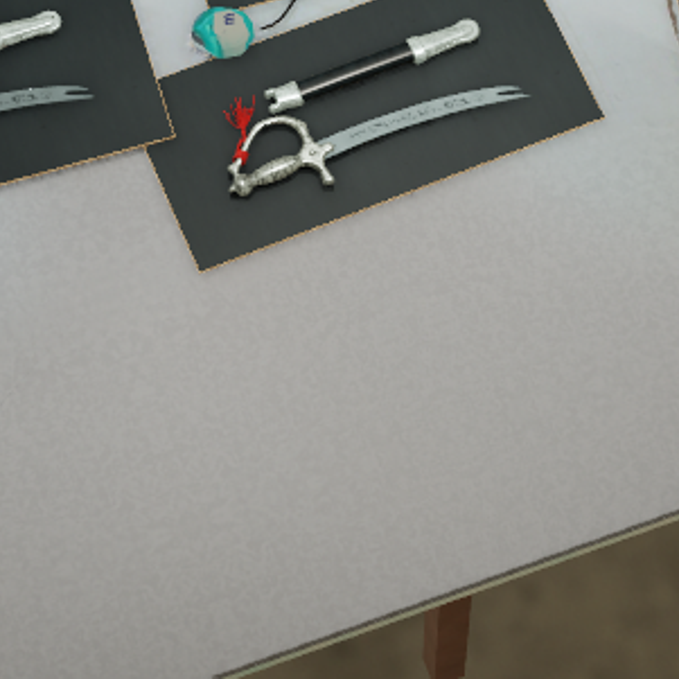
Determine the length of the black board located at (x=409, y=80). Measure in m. 0.52
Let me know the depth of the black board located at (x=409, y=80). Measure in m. 3.88
